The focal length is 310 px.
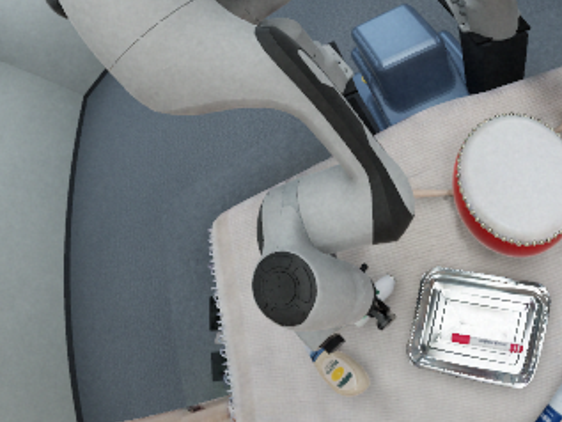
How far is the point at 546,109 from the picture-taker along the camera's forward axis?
472 millimetres

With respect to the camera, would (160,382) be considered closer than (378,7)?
No

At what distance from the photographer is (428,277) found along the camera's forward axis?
526 millimetres

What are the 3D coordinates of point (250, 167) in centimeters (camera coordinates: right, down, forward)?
(-17.8, -26.1, 186.1)

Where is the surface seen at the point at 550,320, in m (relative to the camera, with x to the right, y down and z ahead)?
(0.488, 0.171, 0.391)

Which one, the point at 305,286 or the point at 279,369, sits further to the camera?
the point at 279,369

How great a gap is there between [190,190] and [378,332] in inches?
70.60

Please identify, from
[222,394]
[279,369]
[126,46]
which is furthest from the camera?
[222,394]

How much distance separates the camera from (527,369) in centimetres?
38.2

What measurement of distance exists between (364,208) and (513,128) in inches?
13.50

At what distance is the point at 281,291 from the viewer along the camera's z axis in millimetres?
281

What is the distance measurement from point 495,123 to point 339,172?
1.075 ft

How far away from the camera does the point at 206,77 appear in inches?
8.49

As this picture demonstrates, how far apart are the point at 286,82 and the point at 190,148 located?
7.064ft

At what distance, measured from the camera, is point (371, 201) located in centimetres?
29.1

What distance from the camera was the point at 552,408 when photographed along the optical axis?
0.312 meters

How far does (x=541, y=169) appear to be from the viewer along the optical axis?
365 millimetres
